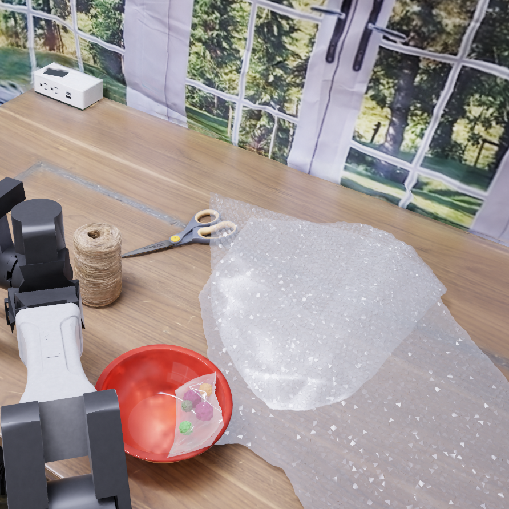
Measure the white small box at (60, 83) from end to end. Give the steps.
True size ≈ 15.8 cm
Endpoints: (32, 73), (101, 98)
Size in pixels = sqrt((101 - 32)^2 + (98 - 73)^2) = 73 px
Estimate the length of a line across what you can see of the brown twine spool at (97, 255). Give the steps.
True size ≈ 12.2 cm
Endpoints: (97, 222), (97, 306)
Size in pixels = 306 - 222 = 84 px
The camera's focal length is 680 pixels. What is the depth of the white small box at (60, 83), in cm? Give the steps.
Distance from the camera = focal length * true size / size in pixels = 680 * 15.8 / 73 = 147.2 cm
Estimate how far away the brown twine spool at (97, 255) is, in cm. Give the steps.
Distance from the camera = focal length * true size / size in pixels = 680 * 12.2 / 84 = 98.8 cm
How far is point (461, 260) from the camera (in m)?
1.100
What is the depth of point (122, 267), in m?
1.056
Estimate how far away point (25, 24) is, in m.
1.496
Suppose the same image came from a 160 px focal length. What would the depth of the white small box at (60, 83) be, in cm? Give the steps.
Distance from the camera = focal length * true size / size in pixels = 160 * 15.8 / 73 = 34.6 cm
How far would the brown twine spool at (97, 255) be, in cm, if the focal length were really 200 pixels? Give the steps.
Distance from the camera = focal length * true size / size in pixels = 200 * 12.2 / 84 = 29.0 cm
